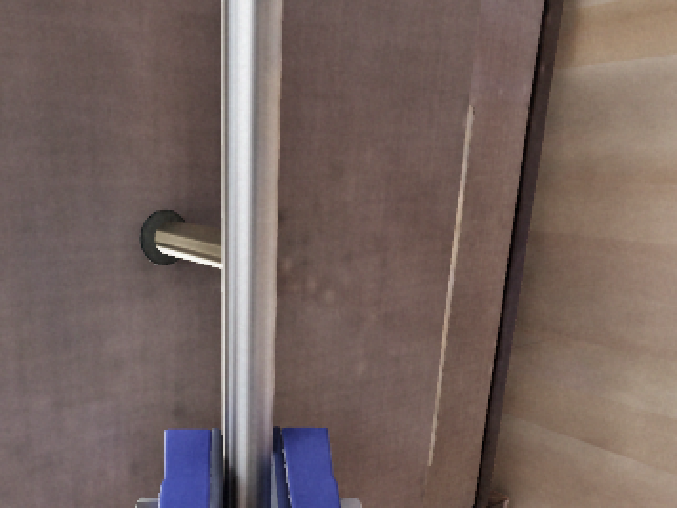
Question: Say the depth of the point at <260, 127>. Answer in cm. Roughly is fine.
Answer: ~11 cm

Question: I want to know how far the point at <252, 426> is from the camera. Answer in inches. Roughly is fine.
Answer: ~4 in

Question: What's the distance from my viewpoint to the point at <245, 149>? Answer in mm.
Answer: ~107 mm

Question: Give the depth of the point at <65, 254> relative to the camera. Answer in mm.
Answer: ~121 mm

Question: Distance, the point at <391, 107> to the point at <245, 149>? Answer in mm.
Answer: ~81 mm

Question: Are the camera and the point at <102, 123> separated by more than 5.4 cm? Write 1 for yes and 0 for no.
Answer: 1

